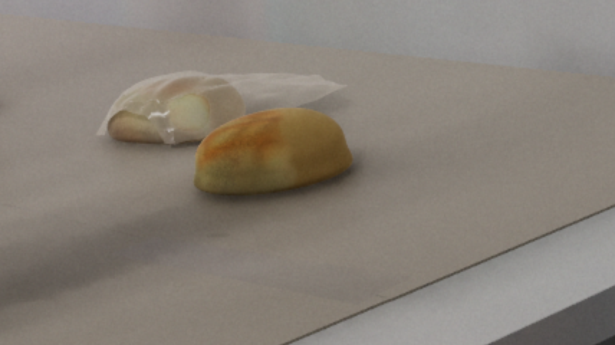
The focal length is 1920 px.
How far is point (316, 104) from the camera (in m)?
1.381
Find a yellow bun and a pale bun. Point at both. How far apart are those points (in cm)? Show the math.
Yellow bun: pixel (260, 144), depth ≈ 116.7 cm
Pale bun: pixel (177, 102), depth ≈ 132.6 cm
Offset across the image ≈ 6.7 cm
Depth offset = 132.6 - 116.7 = 15.9 cm
Total distance = √(offset across the image² + depth offset²) = √(6.7² + 15.9²) = 17.3 cm
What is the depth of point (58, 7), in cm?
193.9
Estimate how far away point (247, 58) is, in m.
1.581
